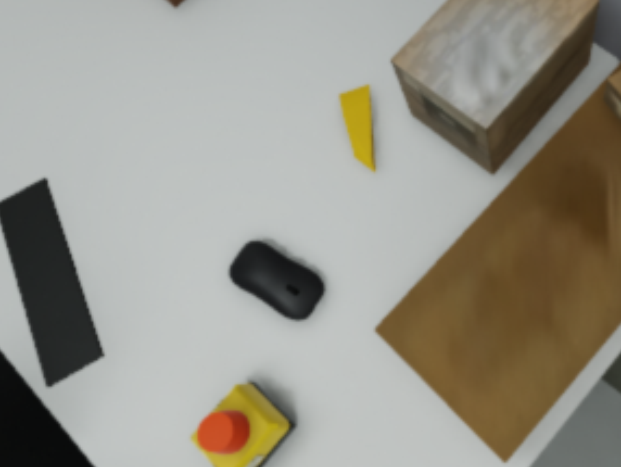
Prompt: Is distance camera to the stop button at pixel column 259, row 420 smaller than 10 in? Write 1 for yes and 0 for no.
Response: 0

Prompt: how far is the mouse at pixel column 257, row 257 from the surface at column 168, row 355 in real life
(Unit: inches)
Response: 6.0

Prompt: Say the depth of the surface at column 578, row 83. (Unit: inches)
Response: 30.5

